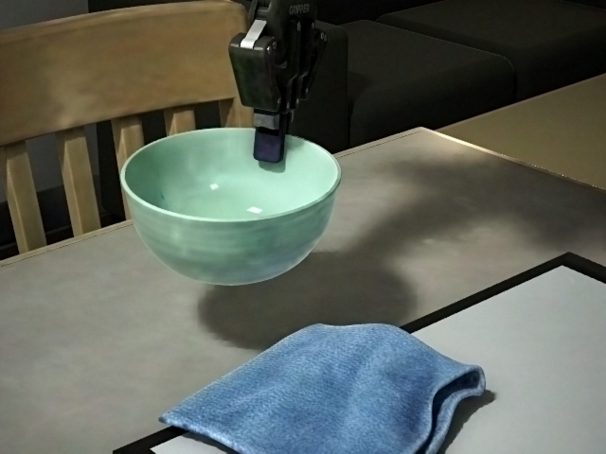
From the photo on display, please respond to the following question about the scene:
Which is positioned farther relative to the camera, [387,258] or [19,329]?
[387,258]

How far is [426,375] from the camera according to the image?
2.388ft

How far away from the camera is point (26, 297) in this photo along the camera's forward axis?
35.48 inches

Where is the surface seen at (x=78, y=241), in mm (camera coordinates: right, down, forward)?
(-191, 12, 995)

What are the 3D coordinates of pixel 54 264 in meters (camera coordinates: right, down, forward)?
(-0.202, 0.030, 0.954)

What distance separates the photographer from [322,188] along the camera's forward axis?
2.742ft

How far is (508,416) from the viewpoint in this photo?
0.73m

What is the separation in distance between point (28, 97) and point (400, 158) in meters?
0.37

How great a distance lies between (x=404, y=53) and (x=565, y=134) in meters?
0.58

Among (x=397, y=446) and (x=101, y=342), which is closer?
(x=397, y=446)

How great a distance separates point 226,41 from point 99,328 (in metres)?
0.45

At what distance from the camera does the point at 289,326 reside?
863mm

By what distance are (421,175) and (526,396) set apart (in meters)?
0.42

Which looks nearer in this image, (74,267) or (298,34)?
(298,34)

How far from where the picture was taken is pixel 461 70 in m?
2.57

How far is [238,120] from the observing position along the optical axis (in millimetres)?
1231

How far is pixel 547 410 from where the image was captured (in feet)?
2.42
